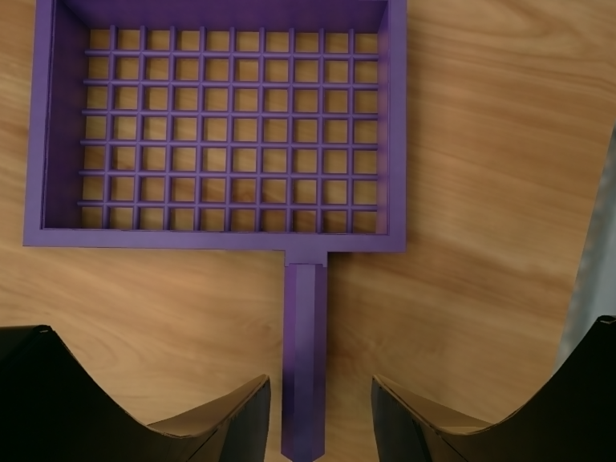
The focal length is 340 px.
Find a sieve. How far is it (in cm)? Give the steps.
Pixel: (54, 46)
Opposite edges: (23, 230), (406, 230)
Size in the image = 406 - 23 = 383 px
Actual size: about 14.2 cm
Depth = focal length * actual size / size in the image = 340 * 14.2 / 383 = 12.6 cm
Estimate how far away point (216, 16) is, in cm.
14.0
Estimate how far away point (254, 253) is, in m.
0.146
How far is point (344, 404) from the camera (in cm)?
14.3
